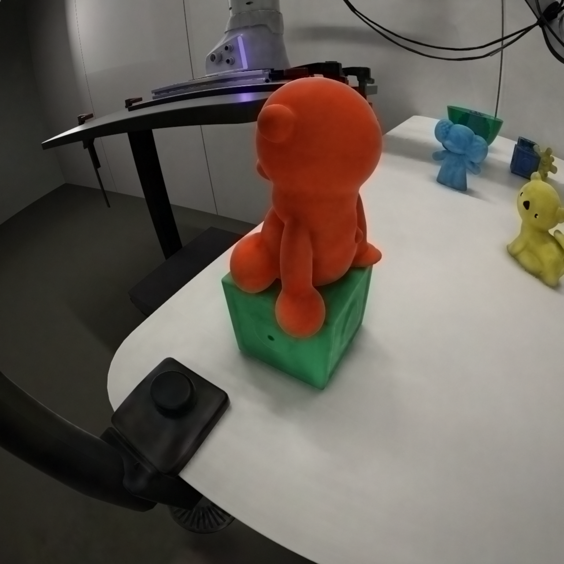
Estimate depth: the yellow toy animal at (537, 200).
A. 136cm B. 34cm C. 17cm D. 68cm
C. 17cm
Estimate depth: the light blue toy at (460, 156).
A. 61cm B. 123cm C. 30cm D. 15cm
C. 30cm
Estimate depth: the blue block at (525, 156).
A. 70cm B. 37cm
B. 37cm
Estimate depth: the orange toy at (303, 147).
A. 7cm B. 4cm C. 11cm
A. 7cm
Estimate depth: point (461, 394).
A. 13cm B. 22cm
A. 13cm
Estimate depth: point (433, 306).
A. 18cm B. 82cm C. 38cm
A. 18cm
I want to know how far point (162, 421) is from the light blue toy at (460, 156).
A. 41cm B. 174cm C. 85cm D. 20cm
A. 41cm
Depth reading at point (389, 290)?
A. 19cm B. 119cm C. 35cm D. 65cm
A. 19cm
